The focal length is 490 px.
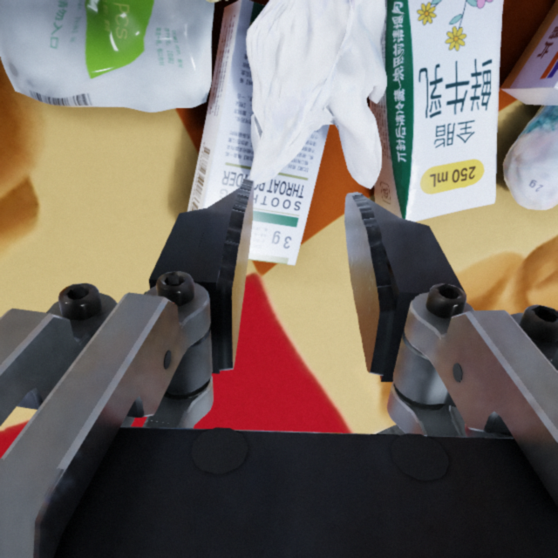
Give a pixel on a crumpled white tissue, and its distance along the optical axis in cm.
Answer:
[299,51], 17.4 cm

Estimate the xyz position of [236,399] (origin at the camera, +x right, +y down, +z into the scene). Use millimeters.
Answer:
(-27, 76, 309)

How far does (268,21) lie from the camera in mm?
173

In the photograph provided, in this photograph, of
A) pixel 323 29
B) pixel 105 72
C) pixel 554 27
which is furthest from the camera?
pixel 554 27

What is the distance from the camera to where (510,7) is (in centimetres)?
24.3

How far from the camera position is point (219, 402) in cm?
30.6

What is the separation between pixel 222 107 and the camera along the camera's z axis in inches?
8.01

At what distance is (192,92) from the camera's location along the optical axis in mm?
211

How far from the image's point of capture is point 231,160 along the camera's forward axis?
0.698 ft

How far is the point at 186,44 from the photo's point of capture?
197mm

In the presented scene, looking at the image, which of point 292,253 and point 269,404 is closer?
point 292,253

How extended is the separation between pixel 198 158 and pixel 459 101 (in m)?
0.122

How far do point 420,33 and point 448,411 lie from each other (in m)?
0.174

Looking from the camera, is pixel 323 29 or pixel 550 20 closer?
pixel 323 29

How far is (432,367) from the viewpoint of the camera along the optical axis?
7.5 cm

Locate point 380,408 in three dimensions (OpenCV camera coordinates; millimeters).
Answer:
(70, 89, 337)

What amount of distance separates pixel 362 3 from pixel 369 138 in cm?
5.7

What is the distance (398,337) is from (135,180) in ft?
0.616
